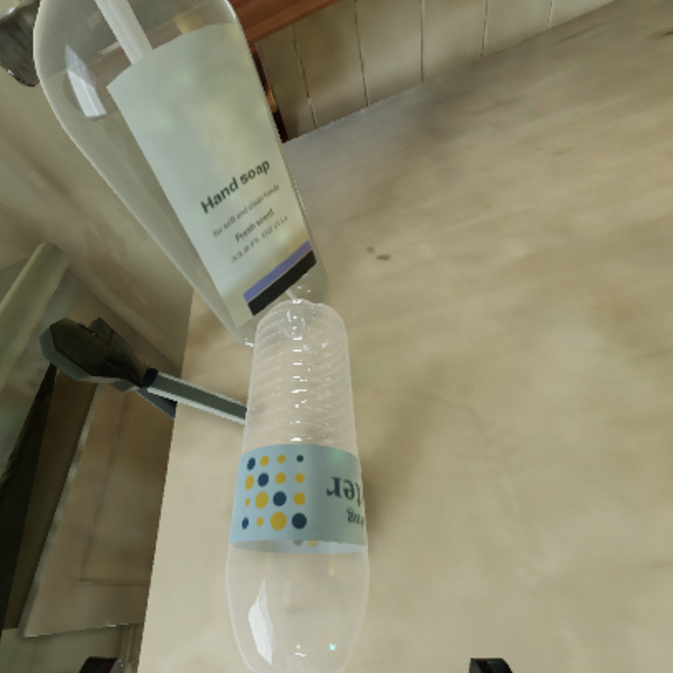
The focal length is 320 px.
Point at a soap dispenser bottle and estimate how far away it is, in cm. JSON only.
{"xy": [226, 181], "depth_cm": 15.4}
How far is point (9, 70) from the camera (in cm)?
30.8
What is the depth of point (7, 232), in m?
0.561
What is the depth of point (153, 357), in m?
0.814
